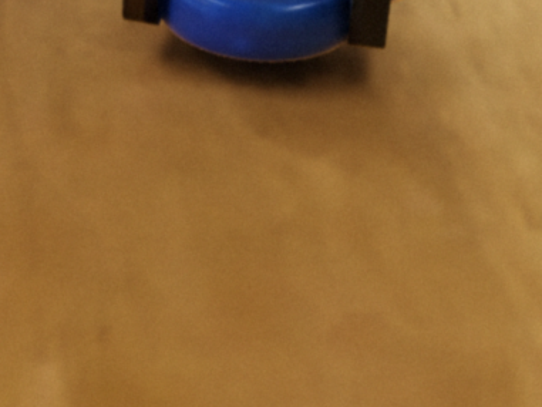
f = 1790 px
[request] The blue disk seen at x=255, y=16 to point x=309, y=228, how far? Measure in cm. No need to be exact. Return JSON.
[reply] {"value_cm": 5}
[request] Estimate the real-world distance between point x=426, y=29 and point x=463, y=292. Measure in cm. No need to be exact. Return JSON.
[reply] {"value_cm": 9}
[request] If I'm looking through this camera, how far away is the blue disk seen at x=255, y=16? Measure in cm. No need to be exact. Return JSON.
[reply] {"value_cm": 32}
